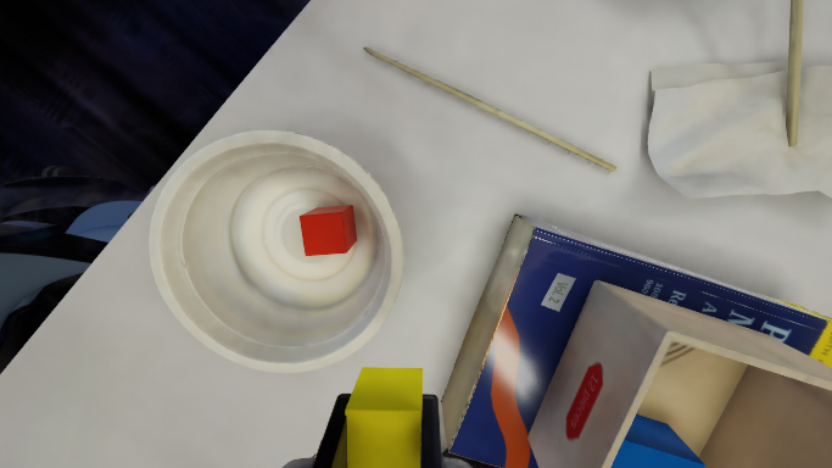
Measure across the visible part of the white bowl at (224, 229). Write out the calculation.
Real size ~ 15.3 cm
Edges: (186, 159), (367, 341)
Size in pixels = sqrt((367 - 186)**2 + (341 - 159)**2) = 257 px
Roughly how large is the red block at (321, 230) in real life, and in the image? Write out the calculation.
Real size ~ 3.8 cm
Edges: (302, 232), (355, 228)
Size in pixels = sqrt((355 - 302)**2 + (232 - 228)**2) = 53 px
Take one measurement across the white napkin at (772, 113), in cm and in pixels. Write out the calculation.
Real size ~ 9.7 cm
Edges: (766, 193), (776, 61)
Size in pixels = sqrt((776 - 766)**2 + (193 - 61)**2) = 132 px
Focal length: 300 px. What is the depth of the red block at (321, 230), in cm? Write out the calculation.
Depth = focal length * real size / size in pixels = 300 * 3.8 / 53 = 21.5 cm
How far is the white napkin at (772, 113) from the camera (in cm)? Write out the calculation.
Depth = focal length * real size / size in pixels = 300 * 9.7 / 132 = 22.0 cm
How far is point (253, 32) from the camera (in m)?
0.909
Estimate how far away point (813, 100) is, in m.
0.207
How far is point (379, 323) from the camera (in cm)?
18.9
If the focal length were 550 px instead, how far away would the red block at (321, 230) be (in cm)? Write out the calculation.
Depth = focal length * real size / size in pixels = 550 * 3.8 / 53 = 39.4 cm
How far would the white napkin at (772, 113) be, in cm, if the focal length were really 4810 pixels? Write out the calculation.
Depth = focal length * real size / size in pixels = 4810 * 9.7 / 132 = 353.5 cm
